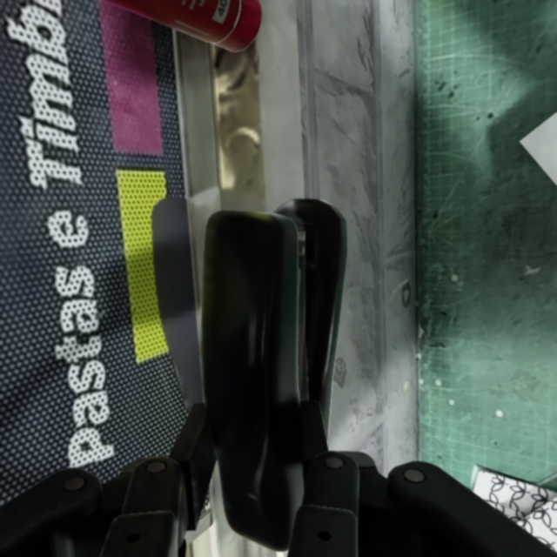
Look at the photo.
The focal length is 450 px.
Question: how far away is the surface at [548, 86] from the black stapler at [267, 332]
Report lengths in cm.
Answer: 35.7 centimeters

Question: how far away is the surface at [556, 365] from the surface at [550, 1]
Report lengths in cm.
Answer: 29.3 centimeters

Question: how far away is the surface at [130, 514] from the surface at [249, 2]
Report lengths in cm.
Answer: 21.4 centimeters

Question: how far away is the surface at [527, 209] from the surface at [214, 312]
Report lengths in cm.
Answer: 34.0 centimeters

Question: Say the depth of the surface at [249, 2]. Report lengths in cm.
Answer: 21.0 centimeters

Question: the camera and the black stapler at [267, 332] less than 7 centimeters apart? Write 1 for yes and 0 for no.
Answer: 0

